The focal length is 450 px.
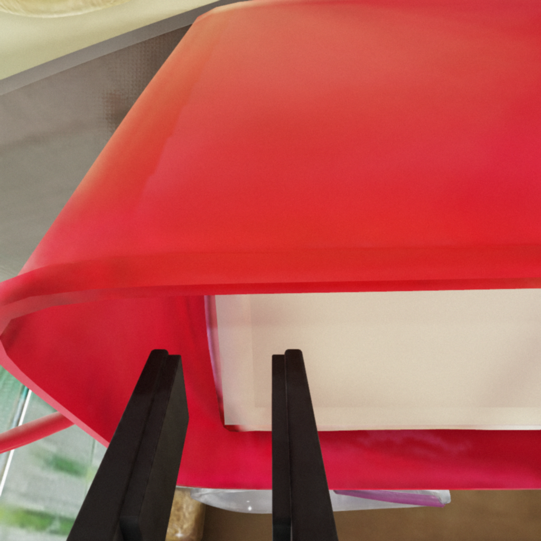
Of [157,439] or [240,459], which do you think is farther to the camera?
[240,459]

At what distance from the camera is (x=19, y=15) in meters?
0.142

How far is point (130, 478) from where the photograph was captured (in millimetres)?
78

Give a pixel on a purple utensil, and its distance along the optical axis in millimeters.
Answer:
[425,498], 458 millimeters

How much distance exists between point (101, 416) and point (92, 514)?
1.15 inches

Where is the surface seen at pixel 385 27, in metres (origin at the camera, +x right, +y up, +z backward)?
(0.028, 0.059, -0.110)

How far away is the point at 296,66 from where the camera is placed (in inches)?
3.75

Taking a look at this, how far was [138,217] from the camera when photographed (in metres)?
0.062

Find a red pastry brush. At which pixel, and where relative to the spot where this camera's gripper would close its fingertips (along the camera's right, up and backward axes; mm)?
(33, 429), offset (-82, -33, -62)

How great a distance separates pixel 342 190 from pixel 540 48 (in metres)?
0.068

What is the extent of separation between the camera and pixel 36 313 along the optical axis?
0.073m

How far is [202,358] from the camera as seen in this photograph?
6.35 inches

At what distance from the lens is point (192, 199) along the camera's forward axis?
0.064 m

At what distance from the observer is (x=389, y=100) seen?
3.22 inches

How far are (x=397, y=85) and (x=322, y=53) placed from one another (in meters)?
0.023

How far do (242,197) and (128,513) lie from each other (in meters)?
0.054

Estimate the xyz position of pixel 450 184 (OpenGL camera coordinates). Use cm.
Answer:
(2.5, 1.2, -6.3)

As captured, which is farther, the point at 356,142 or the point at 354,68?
the point at 354,68

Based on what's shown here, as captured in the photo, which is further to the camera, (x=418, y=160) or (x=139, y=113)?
(x=139, y=113)
